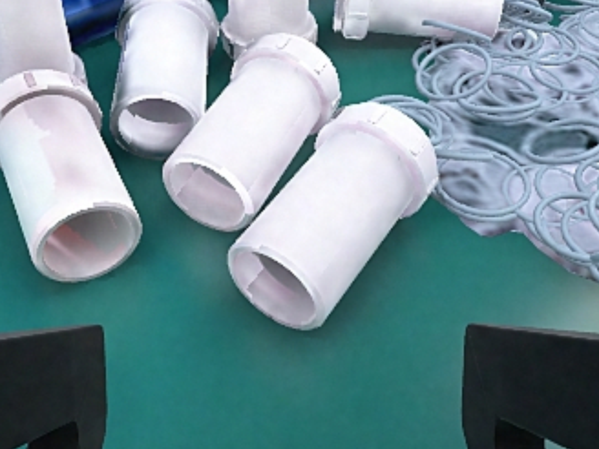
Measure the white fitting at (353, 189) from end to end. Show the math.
Physical size ≈ 5.4 cm
Opposite edges: (261, 311), (408, 118)
Apparent size = √((408 − 261)² + (311 − 118)²) = 243 px
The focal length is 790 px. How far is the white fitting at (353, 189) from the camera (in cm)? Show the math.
Depth = focal length × physical size ÷ apparent size = 790 × 5.4 ÷ 243 = 17.6 cm
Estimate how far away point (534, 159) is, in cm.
20.5
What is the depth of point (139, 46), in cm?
21.2
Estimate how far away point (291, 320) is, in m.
0.168
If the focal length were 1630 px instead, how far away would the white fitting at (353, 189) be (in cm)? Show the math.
Depth = focal length × physical size ÷ apparent size = 1630 × 5.4 ÷ 243 = 36.2 cm
